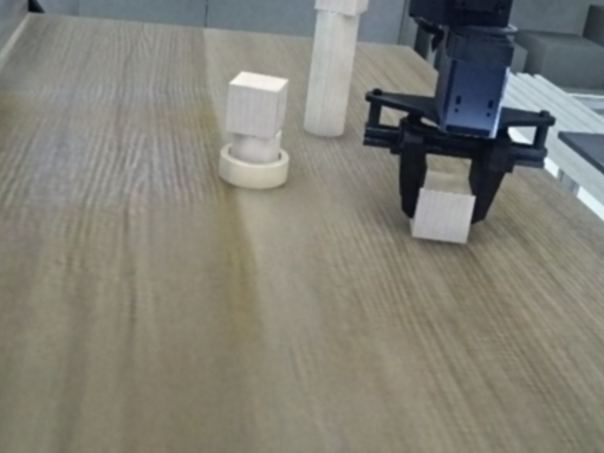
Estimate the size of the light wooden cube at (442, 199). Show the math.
True size ≈ 3.9 cm
Edges: (438, 239), (446, 173)
Apparent size = √((446 - 438)² + (239 - 173)²) = 66 px
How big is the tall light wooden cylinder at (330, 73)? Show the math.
True size ≈ 8.9 cm
Edges: (323, 135), (338, 13)
Apparent size = √((338 - 323)² + (135 - 13)²) = 123 px
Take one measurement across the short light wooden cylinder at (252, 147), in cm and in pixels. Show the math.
True size ≈ 2.9 cm
Edges: (231, 149), (279, 146)
Apparent size = √((279 - 231)² + (149 - 146)²) = 48 px
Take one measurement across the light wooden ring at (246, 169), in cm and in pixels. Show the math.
True size ≈ 4.0 cm
Edges: (219, 163), (286, 170)
Apparent size = √((286 - 219)² + (170 - 163)²) = 67 px
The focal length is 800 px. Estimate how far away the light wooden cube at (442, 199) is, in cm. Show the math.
Distance from the camera = focal length × true size / apparent size = 800 × 3.9 / 66 = 47.3 cm
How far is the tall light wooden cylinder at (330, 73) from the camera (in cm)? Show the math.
Distance from the camera = focal length × true size / apparent size = 800 × 8.9 / 123 = 57.9 cm
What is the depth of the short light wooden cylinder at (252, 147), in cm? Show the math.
Distance from the camera = focal length × true size / apparent size = 800 × 2.9 / 48 = 48.3 cm
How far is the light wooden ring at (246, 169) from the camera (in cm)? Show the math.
Distance from the camera = focal length × true size / apparent size = 800 × 4.0 / 67 = 47.8 cm
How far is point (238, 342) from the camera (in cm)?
33.1
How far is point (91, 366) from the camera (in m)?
0.304
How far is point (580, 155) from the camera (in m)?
0.603
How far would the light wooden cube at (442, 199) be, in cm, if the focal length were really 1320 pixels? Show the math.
Distance from the camera = focal length × true size / apparent size = 1320 × 3.9 / 66 = 78.0 cm
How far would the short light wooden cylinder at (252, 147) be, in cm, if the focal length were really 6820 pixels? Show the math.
Distance from the camera = focal length × true size / apparent size = 6820 × 2.9 / 48 = 412.0 cm
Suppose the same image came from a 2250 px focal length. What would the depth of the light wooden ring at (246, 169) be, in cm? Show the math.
Distance from the camera = focal length × true size / apparent size = 2250 × 4.0 / 67 = 134.3 cm
